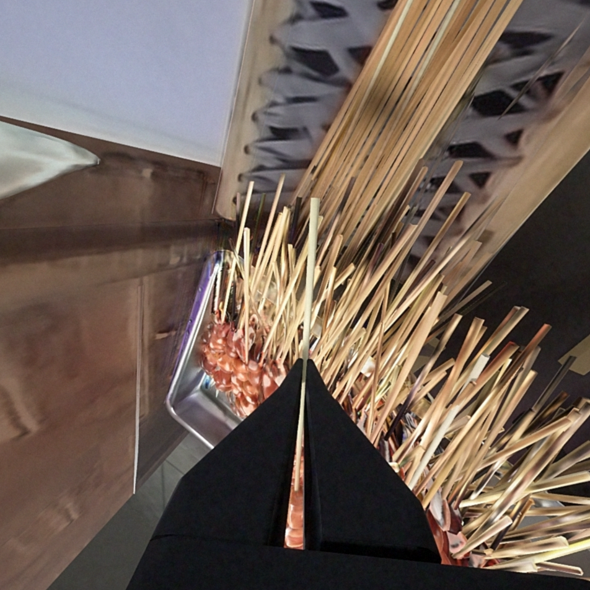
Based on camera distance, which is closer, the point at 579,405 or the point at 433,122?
the point at 579,405

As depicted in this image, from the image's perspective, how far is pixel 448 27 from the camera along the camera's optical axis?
0.396 ft

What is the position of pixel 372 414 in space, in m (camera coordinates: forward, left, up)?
(0.136, -0.051, -0.078)

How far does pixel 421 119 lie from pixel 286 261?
139 millimetres

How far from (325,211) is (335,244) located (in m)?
0.066

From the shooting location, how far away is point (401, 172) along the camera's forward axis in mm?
156

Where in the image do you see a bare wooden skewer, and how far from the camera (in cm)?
(361, 191), 16.5 cm

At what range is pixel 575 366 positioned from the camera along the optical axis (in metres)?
0.324

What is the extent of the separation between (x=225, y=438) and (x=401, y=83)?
0.732 feet

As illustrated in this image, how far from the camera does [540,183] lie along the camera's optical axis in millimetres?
122

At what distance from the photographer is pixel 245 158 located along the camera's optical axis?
0.609ft

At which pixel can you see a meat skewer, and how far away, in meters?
(443,427), 0.116 meters

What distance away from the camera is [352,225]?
0.185 metres

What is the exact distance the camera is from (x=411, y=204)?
0.523 ft

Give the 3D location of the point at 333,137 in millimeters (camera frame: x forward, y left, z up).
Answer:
(167, -32, 133)

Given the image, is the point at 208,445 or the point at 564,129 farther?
the point at 208,445

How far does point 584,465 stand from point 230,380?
27.7 cm

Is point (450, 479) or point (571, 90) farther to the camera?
point (450, 479)

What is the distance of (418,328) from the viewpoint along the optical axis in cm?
12.3
